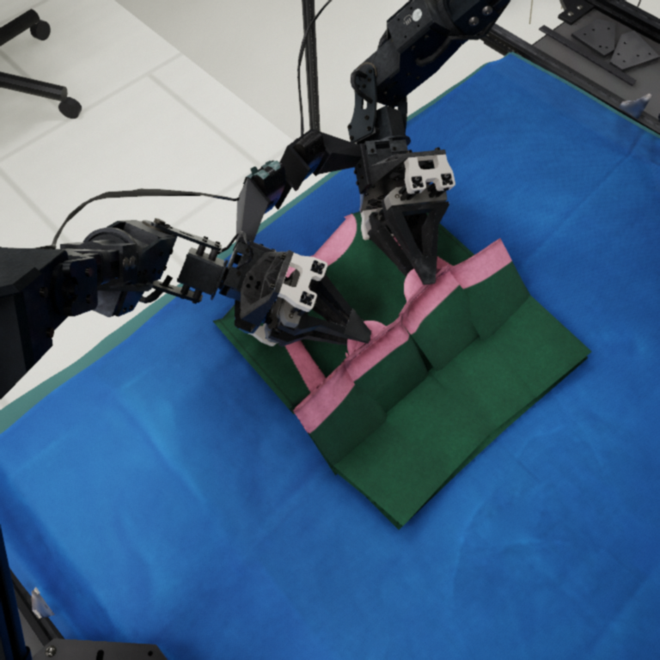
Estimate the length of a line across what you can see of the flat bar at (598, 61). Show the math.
Real span ≈ 15.7 cm
Endpoints: (540, 27), (634, 83)
Span in the image = √((634 − 540)² + (83 − 27)²) = 109 px
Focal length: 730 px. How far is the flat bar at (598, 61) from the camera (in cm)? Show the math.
Distance from the camera = focal length × real span / span in the image = 730 × 15.7 / 109 = 105.1 cm
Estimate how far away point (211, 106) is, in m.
2.007
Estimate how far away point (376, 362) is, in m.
0.704
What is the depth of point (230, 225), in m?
1.792
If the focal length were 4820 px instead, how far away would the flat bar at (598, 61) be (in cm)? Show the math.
Distance from the camera = focal length × real span / span in the image = 4820 × 15.7 / 109 = 694.3 cm
